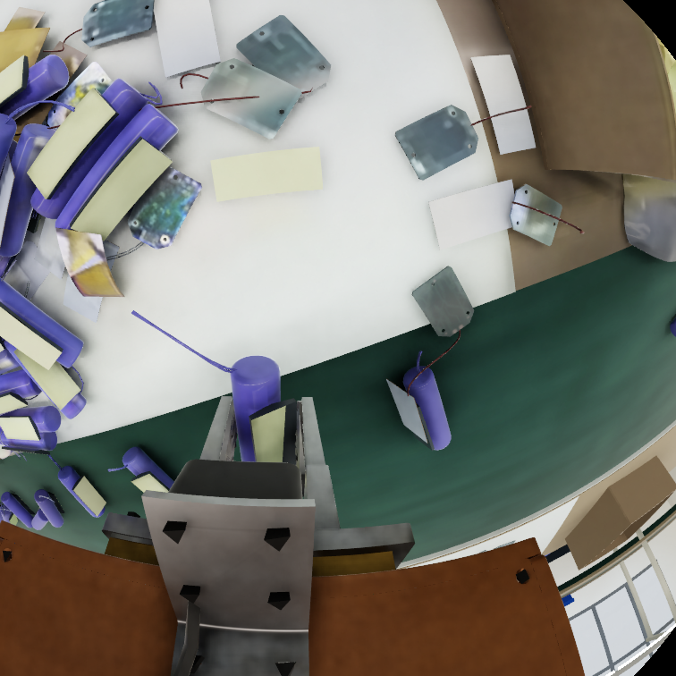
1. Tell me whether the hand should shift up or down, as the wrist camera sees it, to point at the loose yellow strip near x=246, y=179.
up
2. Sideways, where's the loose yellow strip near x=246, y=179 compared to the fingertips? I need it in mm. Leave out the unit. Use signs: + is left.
8
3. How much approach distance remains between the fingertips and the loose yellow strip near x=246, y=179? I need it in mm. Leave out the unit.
37
